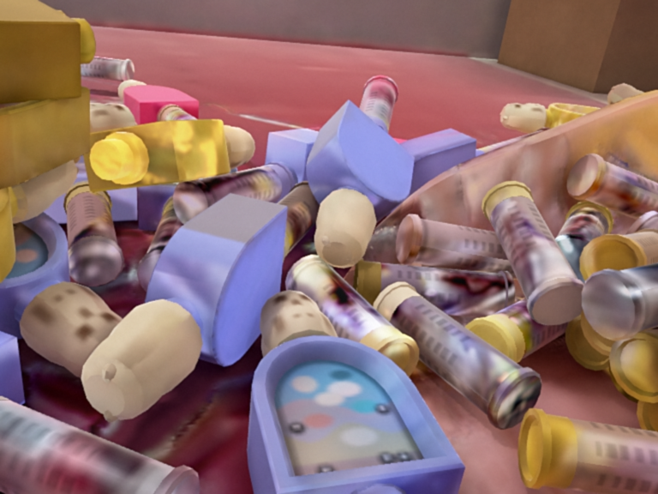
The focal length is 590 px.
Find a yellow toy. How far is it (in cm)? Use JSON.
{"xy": [216, 146], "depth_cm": 28.0}
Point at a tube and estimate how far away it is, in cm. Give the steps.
Pixel: (626, 192)
Edges: (608, 208), (621, 168)
Size in the image = sqrt((621 - 608)^2 + (208 - 168)^2) = 42 px
Real size ≈ 2.0 cm
Distance = focal length * real size / size in the image = 590 * 2.0 / 42 = 28.1 cm
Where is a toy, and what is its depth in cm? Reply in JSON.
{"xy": [357, 171], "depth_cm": 27.9}
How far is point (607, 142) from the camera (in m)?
0.30
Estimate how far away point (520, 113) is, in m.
0.51
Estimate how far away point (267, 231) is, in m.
0.22
